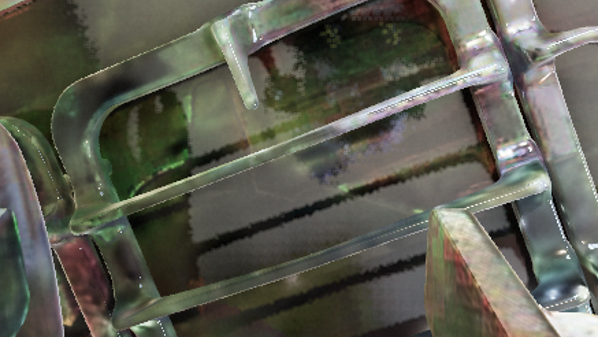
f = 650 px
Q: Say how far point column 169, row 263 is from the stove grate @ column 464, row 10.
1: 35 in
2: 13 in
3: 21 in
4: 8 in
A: 4
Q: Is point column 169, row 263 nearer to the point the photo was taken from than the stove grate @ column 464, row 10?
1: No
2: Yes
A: 1
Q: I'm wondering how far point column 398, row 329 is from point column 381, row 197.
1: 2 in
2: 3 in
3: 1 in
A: 2
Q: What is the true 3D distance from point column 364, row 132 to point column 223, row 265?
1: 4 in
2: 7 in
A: 1
